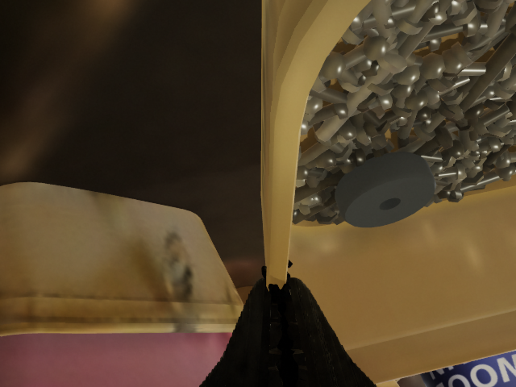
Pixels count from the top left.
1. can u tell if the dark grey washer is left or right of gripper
For the dark grey washer, it's right.
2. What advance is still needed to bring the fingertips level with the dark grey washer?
The dark grey washer is 6.1cm ahead.
